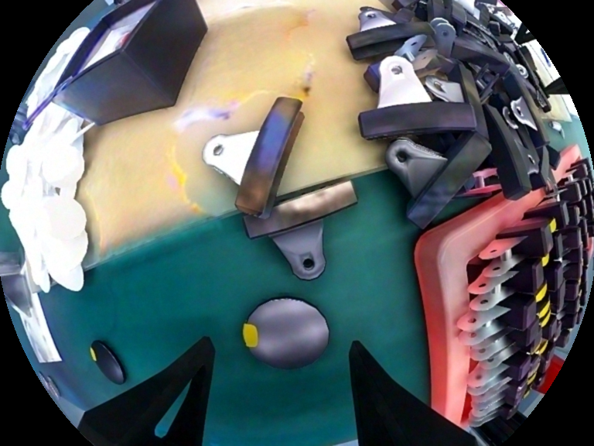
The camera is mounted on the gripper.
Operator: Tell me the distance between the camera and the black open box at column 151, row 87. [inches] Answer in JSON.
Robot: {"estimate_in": 3.2}
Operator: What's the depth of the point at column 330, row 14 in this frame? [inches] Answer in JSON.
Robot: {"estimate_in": 4.5}
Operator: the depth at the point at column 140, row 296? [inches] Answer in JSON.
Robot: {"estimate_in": 4.6}
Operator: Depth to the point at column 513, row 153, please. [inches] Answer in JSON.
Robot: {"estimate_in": 2.5}
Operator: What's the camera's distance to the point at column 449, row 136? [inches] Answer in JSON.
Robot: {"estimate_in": 3.5}
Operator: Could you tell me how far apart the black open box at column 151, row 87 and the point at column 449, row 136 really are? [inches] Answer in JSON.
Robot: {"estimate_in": 6.9}
